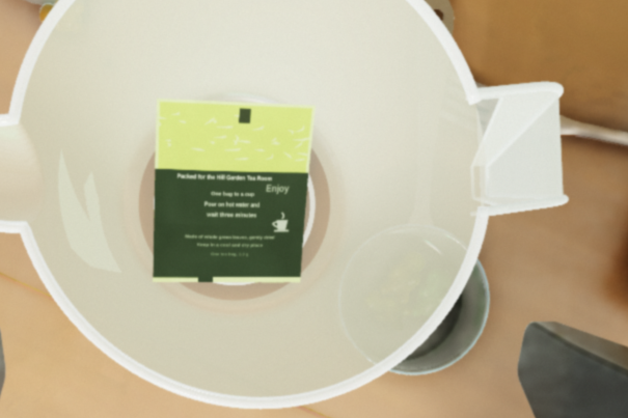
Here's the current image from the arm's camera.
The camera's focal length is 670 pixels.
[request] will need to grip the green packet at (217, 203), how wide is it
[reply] roughly 6.4 cm
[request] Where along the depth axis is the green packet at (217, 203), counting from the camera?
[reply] roughly 27.6 cm
